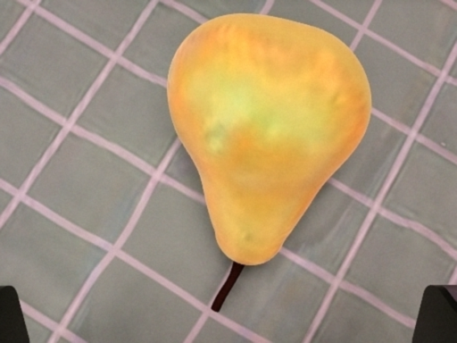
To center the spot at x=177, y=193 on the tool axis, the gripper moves 0.022 m to the left and 0.017 m down.
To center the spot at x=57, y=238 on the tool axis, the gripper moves 0.074 m to the left and 0.033 m down.
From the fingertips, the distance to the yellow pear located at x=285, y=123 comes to 0.054 m.
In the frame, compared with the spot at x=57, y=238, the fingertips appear lower.
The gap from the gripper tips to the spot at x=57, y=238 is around 0.111 m.
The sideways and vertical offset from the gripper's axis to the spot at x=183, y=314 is 0.018 m to the left and 0.063 m down.
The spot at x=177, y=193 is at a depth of 0.179 m.
